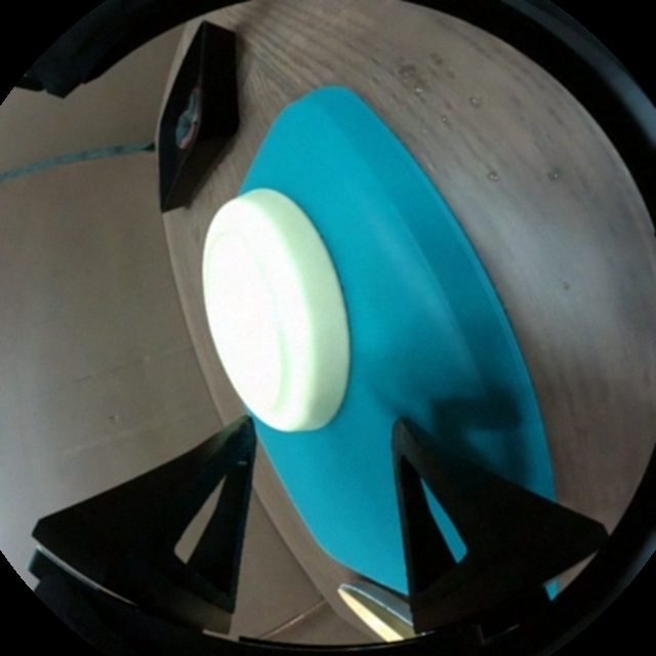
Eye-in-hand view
The spot at column 280, row 454 is how far from the dark tray seen at column 217, row 71 in mm?
roughly 395 millimetres

The spot at column 219, row 437 is how far from the spot at column 290, row 530 in mm?
roughly 516 millimetres

The spot at column 308, row 391 is how far from the spot at column 524, row 467 in mm?
roughly 110 millimetres

The spot at column 192, row 360 is how far from the spot at column 58, row 431 in mm?
roughly 360 millimetres

distance from camera to the dark tray seen at column 217, row 71 in mm?
Around 164 millimetres.

Tell me the distance from the viewpoint to the spot at column 308, row 391. Use mm.
It's roughly 138 millimetres from the lens.

What's the depth of the spot at column 290, row 530 in this frame in mm?
About 432 millimetres from the camera.

I want the depth gap: how far behind the spot at column 280, row 454 is the spot at column 58, row 431 in mm?
Close to 74 millimetres.

